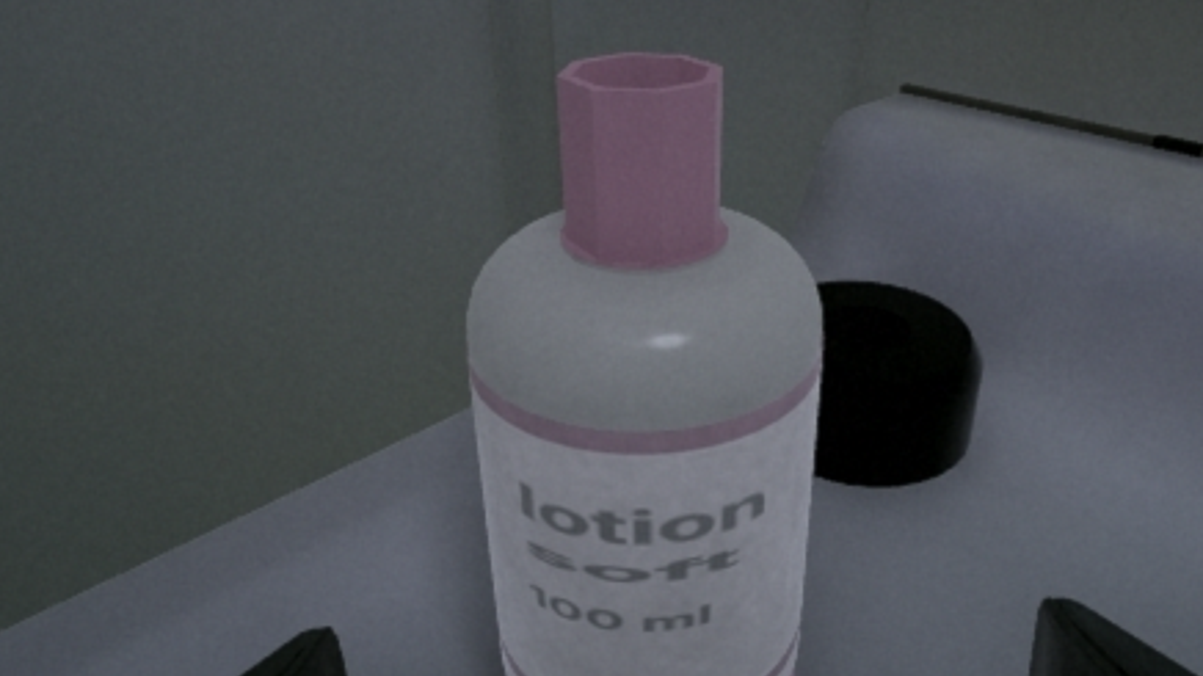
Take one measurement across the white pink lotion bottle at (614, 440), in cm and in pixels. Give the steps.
Actual size ~ 3.9 cm
Edges: (478, 440), (813, 440)
Apparent size = 813 - 478 = 335 px
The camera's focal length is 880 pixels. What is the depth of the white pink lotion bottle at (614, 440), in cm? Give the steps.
Distance = focal length * actual size / apparent size = 880 * 3.9 / 335 = 10.2 cm
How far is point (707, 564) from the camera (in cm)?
10.0
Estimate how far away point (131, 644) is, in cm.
13.7
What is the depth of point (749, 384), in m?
0.09
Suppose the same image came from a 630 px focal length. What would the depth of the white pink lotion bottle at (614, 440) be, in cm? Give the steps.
Distance = focal length * actual size / apparent size = 630 * 3.9 / 335 = 7.3 cm
